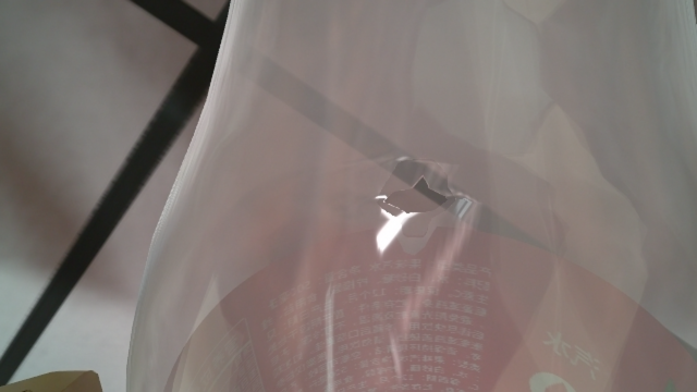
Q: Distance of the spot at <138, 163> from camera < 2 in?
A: no
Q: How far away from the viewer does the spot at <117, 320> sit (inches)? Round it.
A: 4 in
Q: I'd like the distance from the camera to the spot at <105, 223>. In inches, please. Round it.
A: 4 in
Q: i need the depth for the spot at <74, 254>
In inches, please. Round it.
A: 4 in
